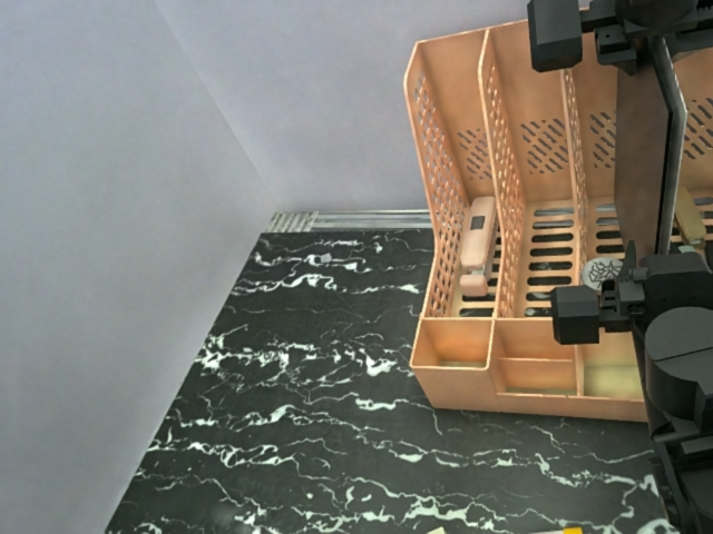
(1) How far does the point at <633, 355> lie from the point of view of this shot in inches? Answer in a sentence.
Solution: The point at <633, 355> has a depth from the camera of 24.5 in.
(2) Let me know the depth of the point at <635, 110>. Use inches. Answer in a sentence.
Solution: The camera is separated from the point at <635, 110> by 22.1 in.
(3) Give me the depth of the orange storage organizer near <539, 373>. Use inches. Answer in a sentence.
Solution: The distance from the camera to the orange storage organizer near <539, 373> is 25.0 in.
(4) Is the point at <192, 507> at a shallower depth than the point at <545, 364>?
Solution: No.
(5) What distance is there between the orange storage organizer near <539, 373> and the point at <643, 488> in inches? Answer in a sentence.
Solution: The actual distance between the orange storage organizer near <539, 373> and the point at <643, 488> is close to 5.6 in.
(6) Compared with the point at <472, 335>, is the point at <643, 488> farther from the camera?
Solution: No.
